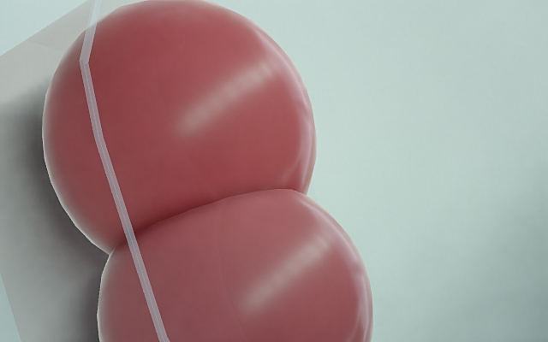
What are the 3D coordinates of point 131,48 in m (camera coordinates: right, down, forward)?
(-0.036, -0.031, 0.516)

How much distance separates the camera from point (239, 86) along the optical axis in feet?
1.689

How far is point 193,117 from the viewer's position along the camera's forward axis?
1.667ft

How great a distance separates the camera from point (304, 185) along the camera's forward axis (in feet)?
1.756

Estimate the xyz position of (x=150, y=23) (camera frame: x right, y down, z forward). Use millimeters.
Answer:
(-32, -38, 522)

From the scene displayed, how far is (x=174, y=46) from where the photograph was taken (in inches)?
20.29

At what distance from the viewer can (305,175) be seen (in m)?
0.534

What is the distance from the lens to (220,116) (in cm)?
51.0

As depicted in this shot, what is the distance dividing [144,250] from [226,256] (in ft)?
0.075

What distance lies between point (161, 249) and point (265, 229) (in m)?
0.027

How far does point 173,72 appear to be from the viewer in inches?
20.12

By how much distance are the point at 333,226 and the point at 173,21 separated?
0.067 meters

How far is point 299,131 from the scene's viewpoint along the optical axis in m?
0.528

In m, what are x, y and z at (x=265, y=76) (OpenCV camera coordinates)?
(-0.002, -0.024, 0.522)

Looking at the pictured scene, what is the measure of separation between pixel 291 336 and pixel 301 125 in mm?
61

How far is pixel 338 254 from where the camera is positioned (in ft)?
1.687

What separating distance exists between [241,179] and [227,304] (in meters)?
0.035

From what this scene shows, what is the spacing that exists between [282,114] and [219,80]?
0.020 m
